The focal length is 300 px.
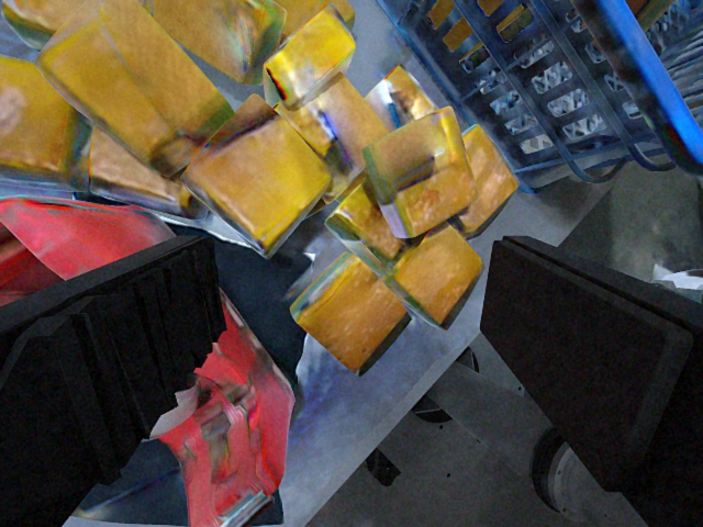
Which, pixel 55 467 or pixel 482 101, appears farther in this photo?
pixel 482 101

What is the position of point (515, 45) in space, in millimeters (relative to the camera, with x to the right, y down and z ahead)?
(127, -169, 229)

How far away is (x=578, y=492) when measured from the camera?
0.430 meters

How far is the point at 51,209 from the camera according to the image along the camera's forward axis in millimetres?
131

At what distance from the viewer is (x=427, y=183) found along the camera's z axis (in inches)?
8.86

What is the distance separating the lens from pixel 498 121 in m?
0.288

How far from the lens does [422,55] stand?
0.292 meters

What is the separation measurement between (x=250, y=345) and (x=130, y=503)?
0.156m

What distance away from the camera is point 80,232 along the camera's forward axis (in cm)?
13.5

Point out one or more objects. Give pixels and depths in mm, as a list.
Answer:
- blue plastic basket (639, 79): 182 mm
- wrapped cake block (322, 43): 203 mm

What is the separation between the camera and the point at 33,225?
0.123 metres

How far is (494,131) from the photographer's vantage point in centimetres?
29.9

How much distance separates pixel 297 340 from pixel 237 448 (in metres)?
0.103

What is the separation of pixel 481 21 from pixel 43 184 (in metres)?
0.348

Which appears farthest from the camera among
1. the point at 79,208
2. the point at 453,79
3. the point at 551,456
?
the point at 551,456

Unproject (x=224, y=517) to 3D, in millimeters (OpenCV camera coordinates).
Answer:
(-64, 128, 149)

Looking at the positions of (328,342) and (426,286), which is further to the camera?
(426,286)

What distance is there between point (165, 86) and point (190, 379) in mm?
165
